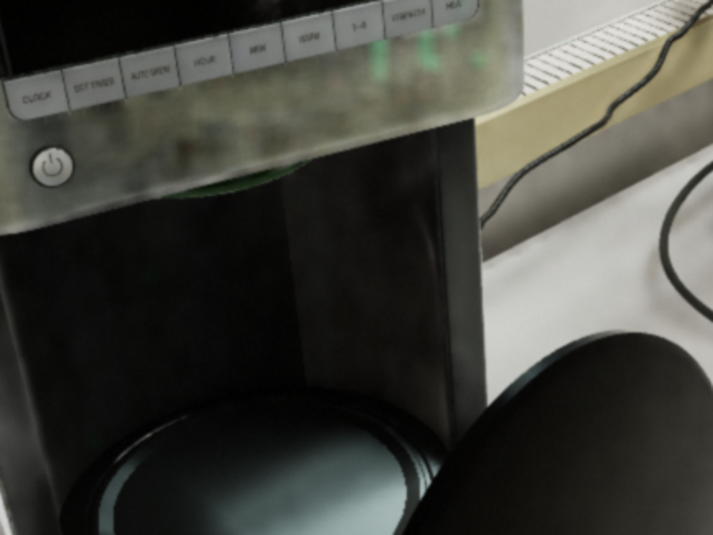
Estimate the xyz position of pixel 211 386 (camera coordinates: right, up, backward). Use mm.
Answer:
(-68, -56, -634)

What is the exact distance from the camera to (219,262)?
1.989 feet

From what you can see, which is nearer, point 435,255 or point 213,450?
point 435,255

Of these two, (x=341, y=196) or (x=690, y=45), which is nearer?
(x=341, y=196)

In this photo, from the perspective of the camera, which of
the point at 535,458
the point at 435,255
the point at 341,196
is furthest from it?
the point at 341,196

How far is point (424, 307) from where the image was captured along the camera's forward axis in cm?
56.9

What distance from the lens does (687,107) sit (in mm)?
1265

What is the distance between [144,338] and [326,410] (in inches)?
3.51

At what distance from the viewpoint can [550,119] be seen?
40.97 inches

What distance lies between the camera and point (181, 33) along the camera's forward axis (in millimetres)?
388

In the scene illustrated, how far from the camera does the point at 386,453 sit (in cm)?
58.6

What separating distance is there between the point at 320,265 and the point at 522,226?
58.4 cm

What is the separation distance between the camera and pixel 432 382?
0.58m

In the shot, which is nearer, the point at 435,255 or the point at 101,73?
the point at 101,73

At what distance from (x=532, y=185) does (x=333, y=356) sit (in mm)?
565

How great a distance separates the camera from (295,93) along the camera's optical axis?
40.9cm

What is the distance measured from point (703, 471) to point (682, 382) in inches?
0.93

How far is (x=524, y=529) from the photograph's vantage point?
21.2cm

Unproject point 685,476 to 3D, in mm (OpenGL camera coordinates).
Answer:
(62, -39, -251)

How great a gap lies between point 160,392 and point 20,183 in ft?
0.81

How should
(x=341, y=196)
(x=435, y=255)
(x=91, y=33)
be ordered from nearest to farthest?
1. (x=91, y=33)
2. (x=435, y=255)
3. (x=341, y=196)

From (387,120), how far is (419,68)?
0.02m

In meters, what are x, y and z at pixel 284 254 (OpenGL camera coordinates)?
(-0.032, 0.006, -0.605)
